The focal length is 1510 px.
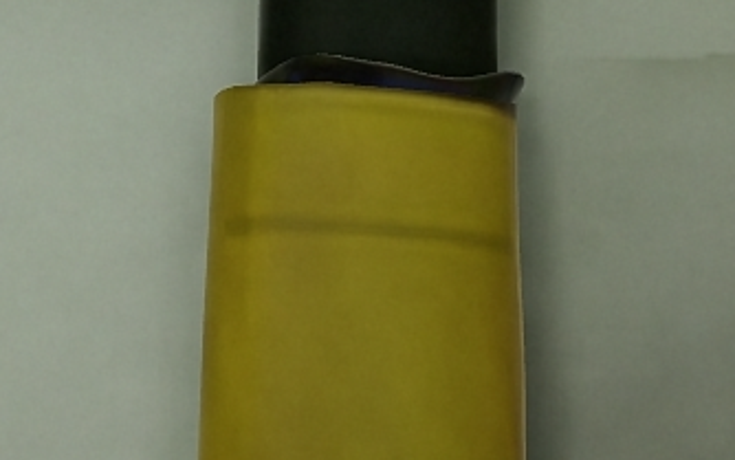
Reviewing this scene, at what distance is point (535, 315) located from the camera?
10.24 inches

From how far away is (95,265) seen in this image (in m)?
0.259

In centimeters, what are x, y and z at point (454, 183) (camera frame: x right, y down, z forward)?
(1.2, -0.6, 21.5)

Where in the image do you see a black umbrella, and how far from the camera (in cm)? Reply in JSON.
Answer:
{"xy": [397, 3], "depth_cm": 22.2}

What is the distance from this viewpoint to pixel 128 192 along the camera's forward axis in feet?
0.855

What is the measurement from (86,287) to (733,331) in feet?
0.362

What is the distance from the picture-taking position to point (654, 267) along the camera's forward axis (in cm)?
26.1

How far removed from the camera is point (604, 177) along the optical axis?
263 millimetres

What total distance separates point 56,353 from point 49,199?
0.088 feet

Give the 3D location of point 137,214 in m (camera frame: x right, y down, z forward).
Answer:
(-0.040, -0.003, 0.260)

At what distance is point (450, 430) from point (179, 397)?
66 millimetres

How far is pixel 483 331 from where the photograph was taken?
0.700 feet

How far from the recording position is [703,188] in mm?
263

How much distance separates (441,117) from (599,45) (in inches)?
2.36

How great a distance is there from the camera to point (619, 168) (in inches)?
10.36
